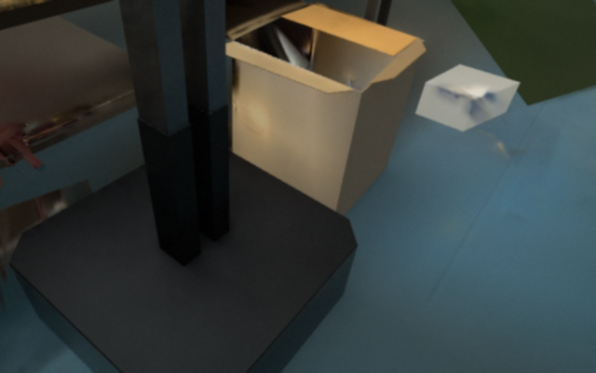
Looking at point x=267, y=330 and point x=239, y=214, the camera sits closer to point x=267, y=330.
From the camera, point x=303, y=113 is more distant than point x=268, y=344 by 368 millimeters.
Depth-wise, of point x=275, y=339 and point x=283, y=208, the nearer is point x=275, y=339.
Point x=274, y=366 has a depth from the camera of 935 millimeters.
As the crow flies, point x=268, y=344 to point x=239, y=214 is 356 millimeters.
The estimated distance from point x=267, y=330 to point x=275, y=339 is 24 millimeters.
